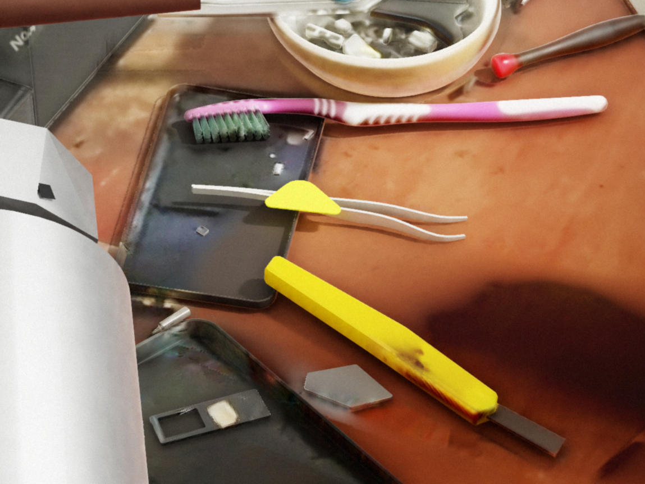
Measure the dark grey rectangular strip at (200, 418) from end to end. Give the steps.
Actual size ≈ 4.5 cm
Edge pixels: (154, 431), (264, 402)
Apparent size = √((264 - 154)² + (431 - 402)²) = 114 px
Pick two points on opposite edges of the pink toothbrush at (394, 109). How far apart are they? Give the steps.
Actual size ≈ 18.6 cm
Edge pixels: (192, 123), (602, 96)
Apparent size = √((602 - 192)² + (123 - 96)²) = 411 px
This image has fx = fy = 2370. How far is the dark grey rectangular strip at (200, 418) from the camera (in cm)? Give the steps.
Distance from the camera = focal length · actual size / apparent size = 2370 · 4.5 / 114 = 93.6 cm
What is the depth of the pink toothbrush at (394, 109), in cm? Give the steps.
Distance from the camera = focal length · actual size / apparent size = 2370 · 18.6 / 411 = 107.3 cm
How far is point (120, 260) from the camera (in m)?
0.99
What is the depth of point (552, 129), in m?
1.07
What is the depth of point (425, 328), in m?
0.96
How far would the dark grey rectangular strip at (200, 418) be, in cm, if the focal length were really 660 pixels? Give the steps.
Distance from the camera = focal length · actual size / apparent size = 660 · 4.5 / 114 = 26.1 cm
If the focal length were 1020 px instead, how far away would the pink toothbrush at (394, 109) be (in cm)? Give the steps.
Distance from the camera = focal length · actual size / apparent size = 1020 · 18.6 / 411 = 46.2 cm
